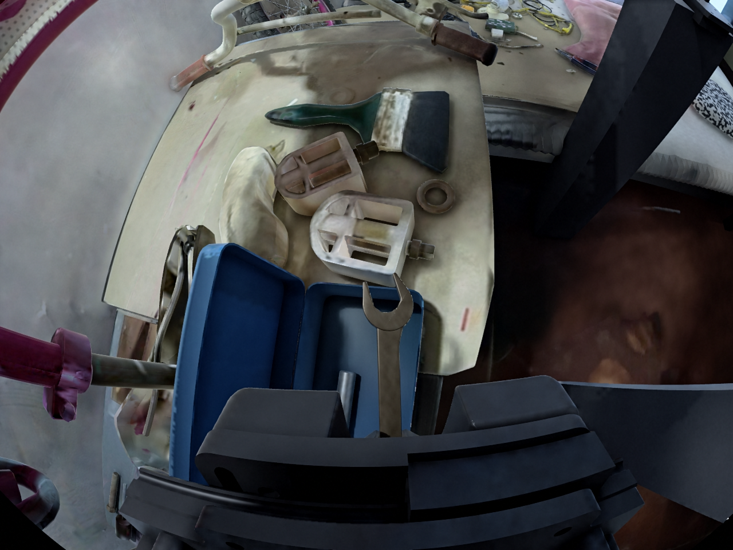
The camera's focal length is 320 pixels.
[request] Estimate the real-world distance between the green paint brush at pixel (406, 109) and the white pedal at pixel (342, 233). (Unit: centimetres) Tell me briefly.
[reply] Around 16.2 centimeters, point to point.
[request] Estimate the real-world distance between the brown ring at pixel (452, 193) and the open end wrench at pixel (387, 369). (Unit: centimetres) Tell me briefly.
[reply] Around 18.5 centimeters, point to point.
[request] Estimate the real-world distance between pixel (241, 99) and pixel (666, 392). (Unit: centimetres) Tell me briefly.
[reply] Around 71.3 centimeters, point to point.
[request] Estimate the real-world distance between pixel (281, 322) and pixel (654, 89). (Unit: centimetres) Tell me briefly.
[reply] Around 65.8 centimeters, point to point.
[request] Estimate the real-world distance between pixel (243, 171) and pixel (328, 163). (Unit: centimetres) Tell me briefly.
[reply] Around 8.5 centimeters, point to point.
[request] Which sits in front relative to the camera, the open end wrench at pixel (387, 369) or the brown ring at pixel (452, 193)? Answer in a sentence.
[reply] The closer one is the open end wrench.
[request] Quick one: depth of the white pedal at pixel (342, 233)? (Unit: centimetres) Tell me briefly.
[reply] Somewhere near 25.2 centimeters.
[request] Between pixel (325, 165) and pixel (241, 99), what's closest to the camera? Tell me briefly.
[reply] Looks like pixel (325, 165).
